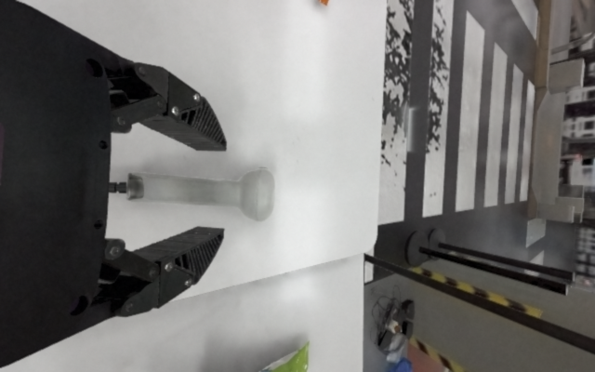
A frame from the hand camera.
[INFO] the white barcode scanner at (248, 194) z-depth (m): 0.228
[INFO] sensor-to-point (245, 82) distance (m): 0.297
[INFO] depth to point (144, 221) (m): 0.241
[INFO] measured distance point (371, 307) to the white barcode scanner at (248, 194) (m): 1.872
[INFO] farther from lens, point (264, 299) or point (218, 58): point (264, 299)
